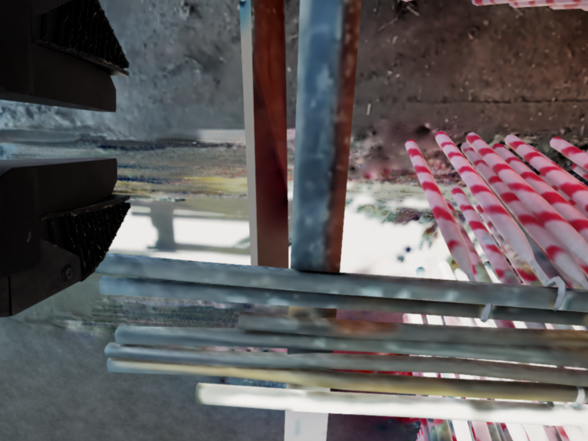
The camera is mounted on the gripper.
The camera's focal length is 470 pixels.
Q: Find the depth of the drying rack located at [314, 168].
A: 22 cm
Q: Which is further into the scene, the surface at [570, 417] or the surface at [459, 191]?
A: the surface at [459, 191]
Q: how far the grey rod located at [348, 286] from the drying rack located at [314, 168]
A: 6 cm
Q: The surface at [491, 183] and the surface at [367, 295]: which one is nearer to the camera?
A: the surface at [367, 295]
